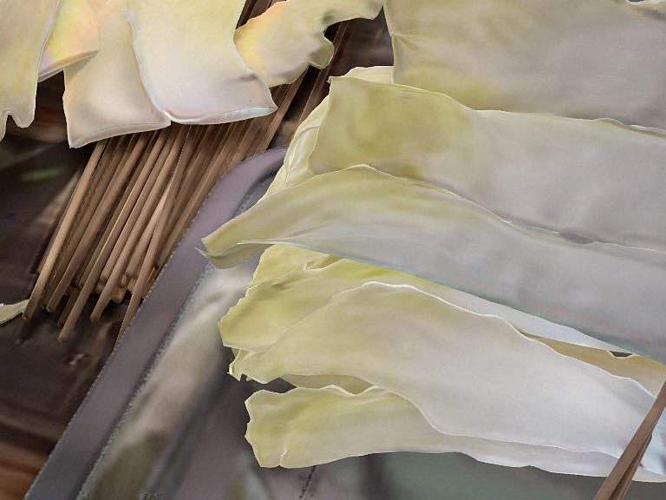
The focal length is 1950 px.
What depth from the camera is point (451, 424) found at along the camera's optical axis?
46.5 cm

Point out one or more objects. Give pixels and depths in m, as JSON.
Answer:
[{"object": "bamboo skewer", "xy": [127, 253], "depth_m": 0.569}, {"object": "loose yellow cabbage leaf", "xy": [207, 81], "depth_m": 0.623}]

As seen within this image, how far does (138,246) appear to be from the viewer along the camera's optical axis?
57.2 centimetres

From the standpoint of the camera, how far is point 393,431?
18.58 inches

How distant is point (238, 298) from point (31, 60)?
4.91 inches

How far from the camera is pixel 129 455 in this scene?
1.617 feet

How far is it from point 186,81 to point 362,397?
169 mm

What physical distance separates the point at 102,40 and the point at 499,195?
24.3 centimetres

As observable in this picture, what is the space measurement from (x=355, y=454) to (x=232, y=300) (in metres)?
0.095

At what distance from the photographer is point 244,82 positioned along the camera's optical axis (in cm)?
62.5

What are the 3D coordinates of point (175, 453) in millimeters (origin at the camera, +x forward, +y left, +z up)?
(508, 41, -53)

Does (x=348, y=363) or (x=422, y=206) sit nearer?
(x=422, y=206)

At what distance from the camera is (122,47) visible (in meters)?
0.650

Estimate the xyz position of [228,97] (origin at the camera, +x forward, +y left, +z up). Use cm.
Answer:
(61.6, 3.3, 4.8)

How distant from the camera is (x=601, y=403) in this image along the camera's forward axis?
452 mm

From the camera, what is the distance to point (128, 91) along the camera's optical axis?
62.9cm

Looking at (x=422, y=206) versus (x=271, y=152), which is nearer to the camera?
(x=422, y=206)

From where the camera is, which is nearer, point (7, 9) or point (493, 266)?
point (493, 266)
